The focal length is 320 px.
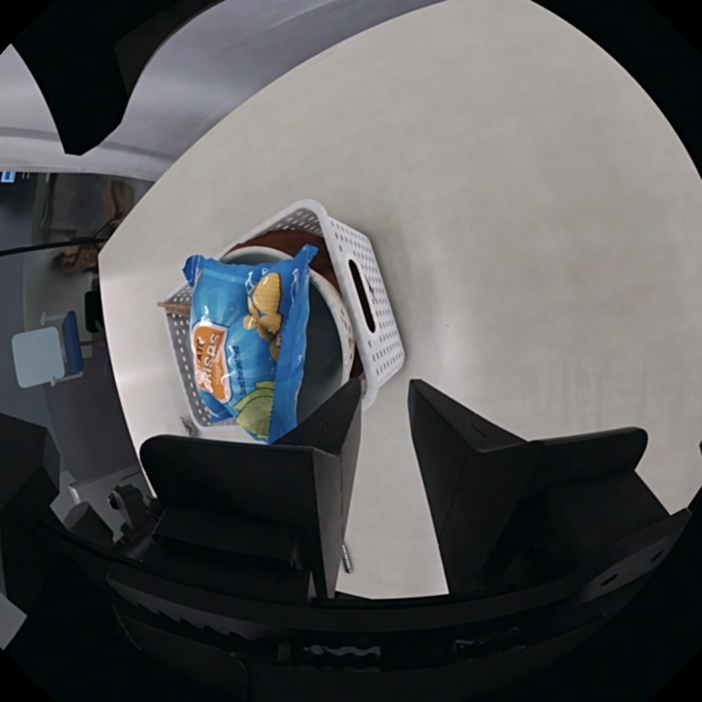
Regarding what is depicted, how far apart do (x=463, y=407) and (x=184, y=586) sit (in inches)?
3.00

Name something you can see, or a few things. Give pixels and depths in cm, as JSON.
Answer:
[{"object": "blue chip bag", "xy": [234, 352], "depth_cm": 15.4}, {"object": "white basket", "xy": [367, 263], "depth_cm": 24.6}]

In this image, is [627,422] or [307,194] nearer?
[627,422]

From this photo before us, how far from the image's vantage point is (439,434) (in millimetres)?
78

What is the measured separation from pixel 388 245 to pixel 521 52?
238mm

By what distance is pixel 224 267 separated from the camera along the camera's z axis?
0.17 metres

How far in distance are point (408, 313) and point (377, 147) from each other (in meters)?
0.16

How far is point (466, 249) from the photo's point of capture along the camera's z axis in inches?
9.18

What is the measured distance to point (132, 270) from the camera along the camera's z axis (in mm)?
493

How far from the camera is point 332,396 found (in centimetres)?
9.1

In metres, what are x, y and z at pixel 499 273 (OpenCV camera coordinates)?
(0.116, -0.061, 0.225)

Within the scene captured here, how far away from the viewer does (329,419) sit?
0.248 feet

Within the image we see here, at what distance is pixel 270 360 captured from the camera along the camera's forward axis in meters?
0.17

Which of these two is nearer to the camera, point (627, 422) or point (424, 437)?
point (424, 437)

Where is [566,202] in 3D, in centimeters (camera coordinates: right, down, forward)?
(16.7, -11.5, 18.7)

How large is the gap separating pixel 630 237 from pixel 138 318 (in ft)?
2.30

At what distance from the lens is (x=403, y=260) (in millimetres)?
260

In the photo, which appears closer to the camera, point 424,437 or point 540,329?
point 424,437
